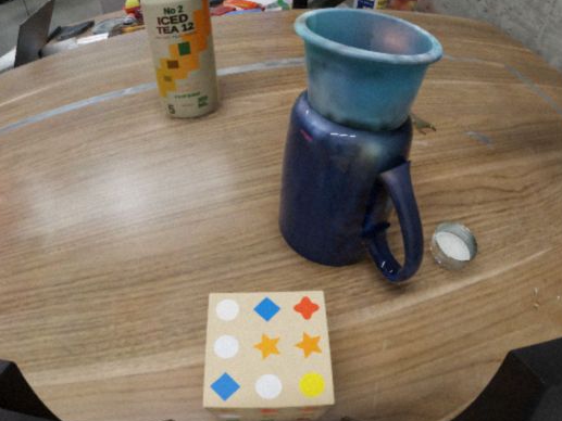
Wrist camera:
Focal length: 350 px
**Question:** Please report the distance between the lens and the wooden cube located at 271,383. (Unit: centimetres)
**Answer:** ~13.7 cm.

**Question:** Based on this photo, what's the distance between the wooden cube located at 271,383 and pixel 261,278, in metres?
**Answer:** ~0.104 m.

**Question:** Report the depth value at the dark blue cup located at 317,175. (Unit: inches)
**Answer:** ~7.5 in.

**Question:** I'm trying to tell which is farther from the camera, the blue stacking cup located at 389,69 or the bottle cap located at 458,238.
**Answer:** The bottle cap.

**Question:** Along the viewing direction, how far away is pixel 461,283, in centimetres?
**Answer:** ~23.8 cm.

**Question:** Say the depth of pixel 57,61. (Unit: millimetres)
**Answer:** ~509 mm.

